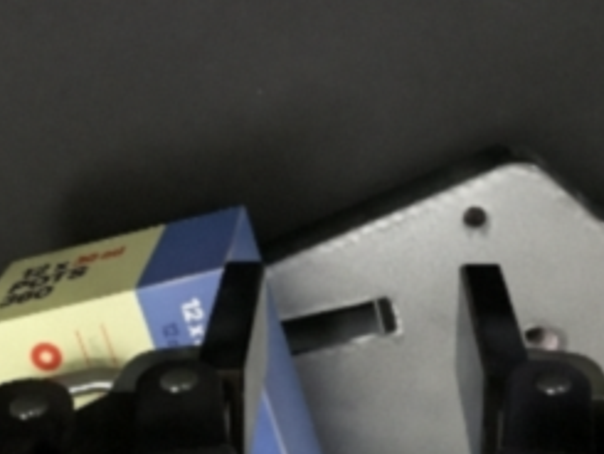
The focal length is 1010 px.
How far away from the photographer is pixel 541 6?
289 millimetres

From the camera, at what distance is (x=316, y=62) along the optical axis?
0.979 feet

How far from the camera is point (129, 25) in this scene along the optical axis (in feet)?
0.975

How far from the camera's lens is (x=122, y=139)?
31.1cm

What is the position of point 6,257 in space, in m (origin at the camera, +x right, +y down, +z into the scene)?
(-0.094, 0.009, 0.328)

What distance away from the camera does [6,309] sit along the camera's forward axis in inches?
10.65

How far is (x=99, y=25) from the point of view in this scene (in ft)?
0.976

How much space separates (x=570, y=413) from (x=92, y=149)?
215 millimetres

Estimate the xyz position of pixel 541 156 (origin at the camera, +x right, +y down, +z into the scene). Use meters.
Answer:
(0.073, -0.022, 0.306)

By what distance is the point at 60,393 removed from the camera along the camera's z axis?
0.437 feet

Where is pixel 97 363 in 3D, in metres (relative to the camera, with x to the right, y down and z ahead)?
(-0.052, 0.035, 0.266)

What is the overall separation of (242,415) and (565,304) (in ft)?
0.585

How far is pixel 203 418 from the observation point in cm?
12.8

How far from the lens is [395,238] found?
0.971 ft
